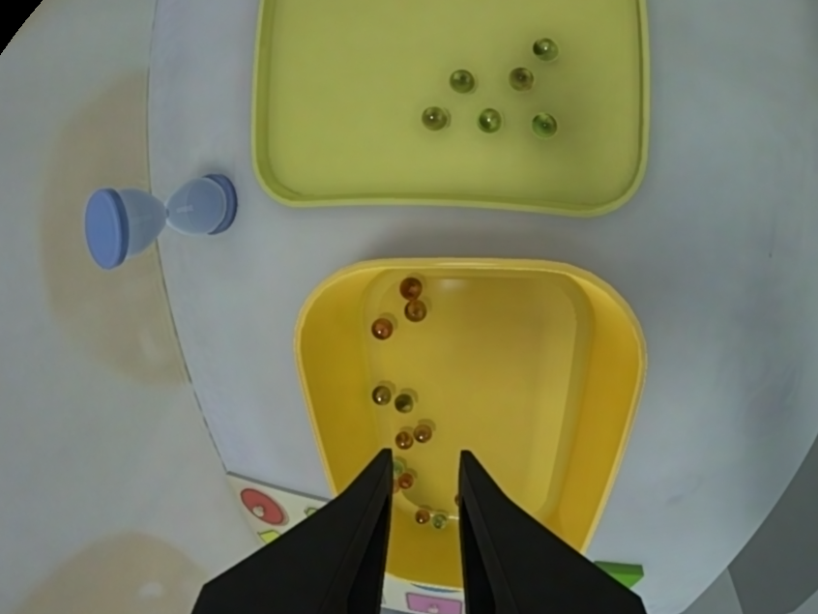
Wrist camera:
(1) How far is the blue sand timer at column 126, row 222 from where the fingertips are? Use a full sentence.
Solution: The straight-line distance between the gripper tips and the blue sand timer at column 126, row 222 is 16.9 centimeters.
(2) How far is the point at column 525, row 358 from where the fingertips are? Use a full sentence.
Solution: The straight-line distance between the gripper tips and the point at column 525, row 358 is 11.1 centimeters.
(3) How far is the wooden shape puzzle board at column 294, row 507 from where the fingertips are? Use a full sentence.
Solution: The straight-line distance between the gripper tips and the wooden shape puzzle board at column 294, row 507 is 26.7 centimeters.
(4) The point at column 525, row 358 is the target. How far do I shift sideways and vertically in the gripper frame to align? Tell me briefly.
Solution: You'd move 5.5 centimeters to the right and 1.1 centimeters down.
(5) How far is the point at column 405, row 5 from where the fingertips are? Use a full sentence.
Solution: The straight-line distance between the gripper tips and the point at column 405, row 5 is 21.8 centimeters.
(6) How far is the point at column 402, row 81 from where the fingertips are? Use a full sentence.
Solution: The straight-line distance between the gripper tips and the point at column 402, row 81 is 17.8 centimeters.
